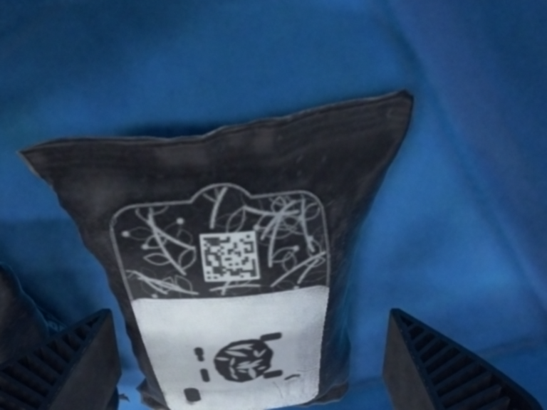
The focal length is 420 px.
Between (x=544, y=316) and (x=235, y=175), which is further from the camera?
(x=544, y=316)

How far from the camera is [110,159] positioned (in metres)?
0.10

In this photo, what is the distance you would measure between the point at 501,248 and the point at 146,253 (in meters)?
0.11

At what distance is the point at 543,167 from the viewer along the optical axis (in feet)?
0.23

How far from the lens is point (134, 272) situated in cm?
10.8

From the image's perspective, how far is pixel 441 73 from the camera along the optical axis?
8.8 cm

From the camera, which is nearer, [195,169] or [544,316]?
[195,169]

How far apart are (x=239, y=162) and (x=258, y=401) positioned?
95 mm

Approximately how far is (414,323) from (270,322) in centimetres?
4.2

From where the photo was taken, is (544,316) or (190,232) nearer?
(190,232)

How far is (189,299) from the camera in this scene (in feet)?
0.37

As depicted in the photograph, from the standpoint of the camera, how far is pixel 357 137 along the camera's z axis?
0.10m

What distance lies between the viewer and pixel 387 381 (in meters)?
0.13

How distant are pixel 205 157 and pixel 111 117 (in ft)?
0.13

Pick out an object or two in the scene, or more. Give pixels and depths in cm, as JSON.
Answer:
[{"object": "black packet", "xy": [228, 320], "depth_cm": 12.0}]

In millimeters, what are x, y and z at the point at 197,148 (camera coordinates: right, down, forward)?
(-17, -12, 93)

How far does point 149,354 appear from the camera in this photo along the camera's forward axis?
12.9 centimetres

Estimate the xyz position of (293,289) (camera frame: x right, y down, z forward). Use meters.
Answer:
(0.005, 0.023, 0.115)
